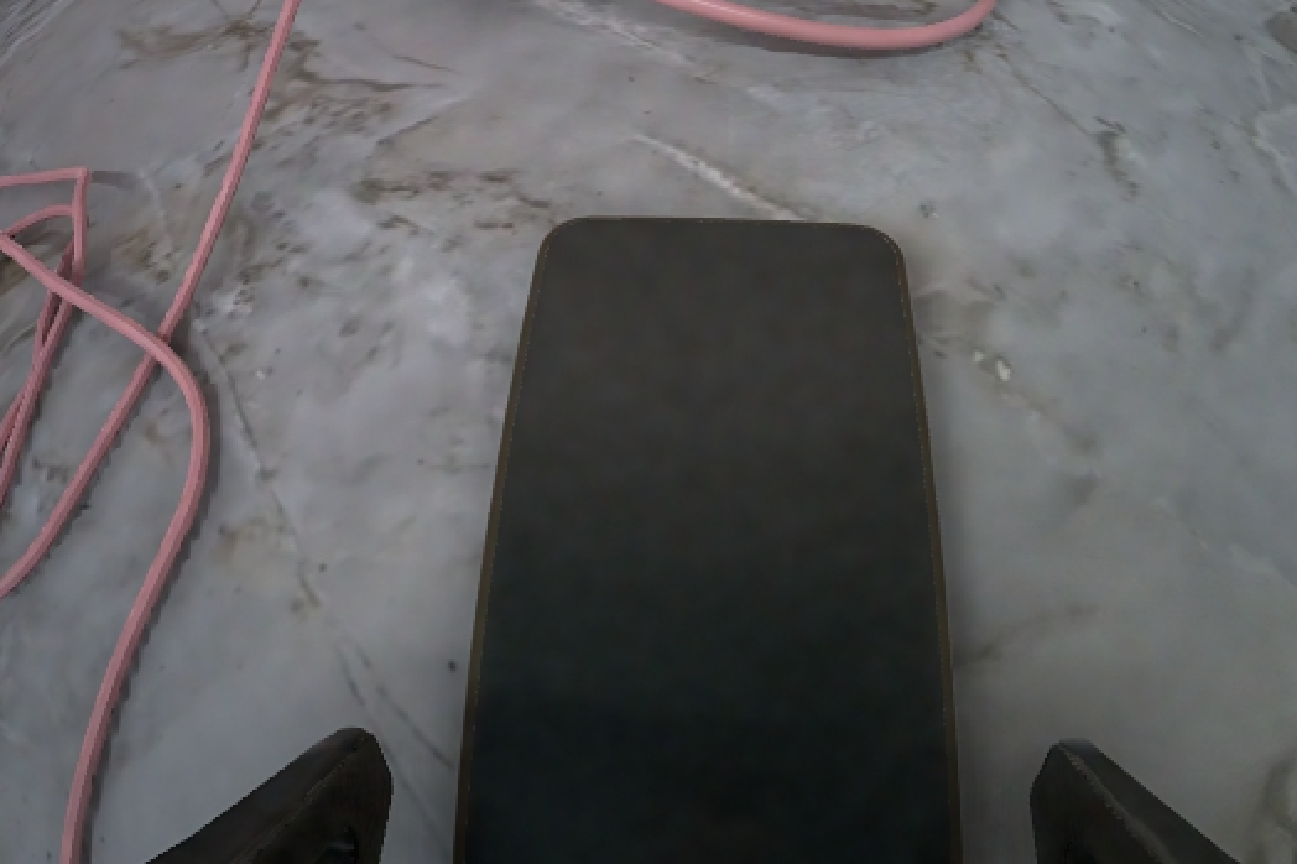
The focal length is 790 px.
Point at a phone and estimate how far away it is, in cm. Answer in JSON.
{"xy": [627, 729], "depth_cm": 11.1}
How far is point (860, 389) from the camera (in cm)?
14.2
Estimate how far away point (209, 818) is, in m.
0.106
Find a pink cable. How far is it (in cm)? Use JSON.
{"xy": [80, 800], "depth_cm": 10.0}
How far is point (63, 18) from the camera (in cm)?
24.5
